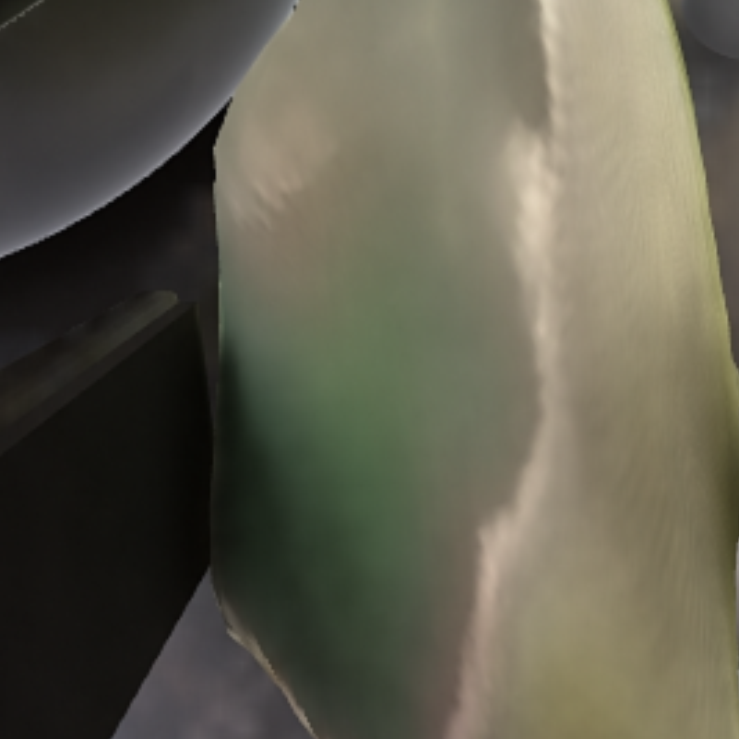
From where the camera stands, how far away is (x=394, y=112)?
0.071 m

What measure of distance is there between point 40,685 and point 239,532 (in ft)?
0.090

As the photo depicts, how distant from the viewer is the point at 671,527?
6.2 cm

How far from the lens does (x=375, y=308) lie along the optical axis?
67mm

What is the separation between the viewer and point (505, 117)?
0.211 ft

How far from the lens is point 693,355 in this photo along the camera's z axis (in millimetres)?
85

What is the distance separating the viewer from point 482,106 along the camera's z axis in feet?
0.217

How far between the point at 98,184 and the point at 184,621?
0.224ft

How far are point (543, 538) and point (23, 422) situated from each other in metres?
0.036

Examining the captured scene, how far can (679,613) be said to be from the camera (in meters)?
0.060

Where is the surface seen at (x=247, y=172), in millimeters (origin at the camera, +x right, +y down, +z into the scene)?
(-11, -18, 79)

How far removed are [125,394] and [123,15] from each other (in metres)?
0.050

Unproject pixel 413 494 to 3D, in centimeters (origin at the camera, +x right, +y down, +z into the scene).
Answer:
(0.3, 0.9, 6.3)

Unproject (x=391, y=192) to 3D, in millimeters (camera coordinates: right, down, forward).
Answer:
(2, -14, 68)

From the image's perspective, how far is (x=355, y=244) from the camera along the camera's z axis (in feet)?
0.228

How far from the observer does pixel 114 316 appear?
84 mm
